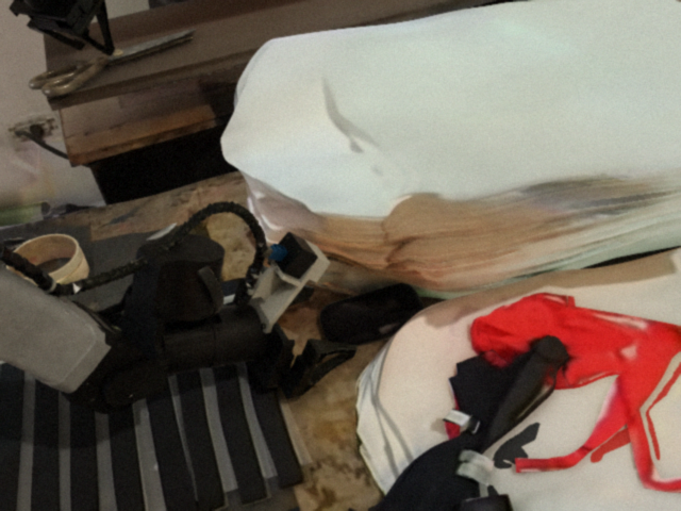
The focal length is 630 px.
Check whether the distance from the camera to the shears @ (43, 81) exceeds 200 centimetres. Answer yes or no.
No

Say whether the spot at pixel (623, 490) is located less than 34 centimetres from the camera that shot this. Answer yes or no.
No

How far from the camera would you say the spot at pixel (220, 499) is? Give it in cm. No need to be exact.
56

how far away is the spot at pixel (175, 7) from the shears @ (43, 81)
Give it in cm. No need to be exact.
30

